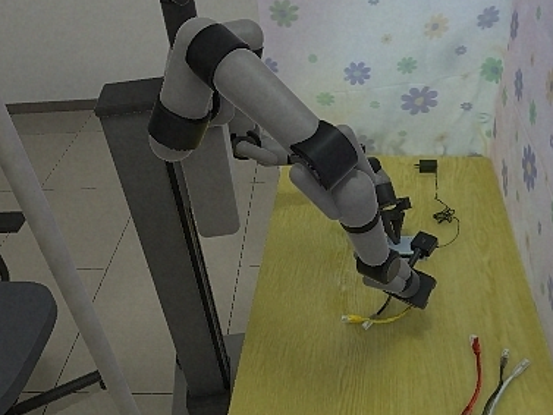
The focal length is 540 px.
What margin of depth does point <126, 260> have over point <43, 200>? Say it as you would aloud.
Two hundred five centimetres.

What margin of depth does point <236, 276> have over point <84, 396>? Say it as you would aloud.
Thirty-seven centimetres.

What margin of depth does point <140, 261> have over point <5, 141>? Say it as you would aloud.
Two hundred eight centimetres.

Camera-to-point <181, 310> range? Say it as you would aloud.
One hundred thirty-six centimetres.

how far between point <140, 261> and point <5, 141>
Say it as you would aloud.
Two hundred fourteen centimetres.

